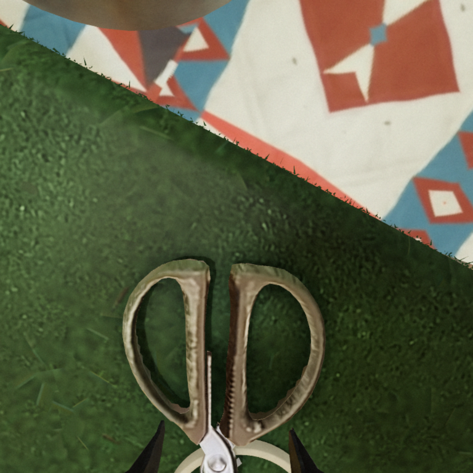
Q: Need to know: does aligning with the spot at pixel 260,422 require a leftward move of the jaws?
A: no
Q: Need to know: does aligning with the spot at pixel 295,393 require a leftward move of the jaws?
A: no
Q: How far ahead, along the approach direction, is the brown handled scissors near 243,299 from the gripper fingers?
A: 3.3cm
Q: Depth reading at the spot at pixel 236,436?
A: 18.5cm
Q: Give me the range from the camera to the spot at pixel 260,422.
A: 18.6cm
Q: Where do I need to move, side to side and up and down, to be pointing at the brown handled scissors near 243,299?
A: right by 0.8cm, up by 4.6cm
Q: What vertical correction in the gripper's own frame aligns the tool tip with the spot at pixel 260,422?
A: down by 2.4cm
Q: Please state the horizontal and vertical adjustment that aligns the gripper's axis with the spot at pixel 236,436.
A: right by 0.5cm, down by 3.0cm
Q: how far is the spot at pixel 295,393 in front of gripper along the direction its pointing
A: 3.5cm
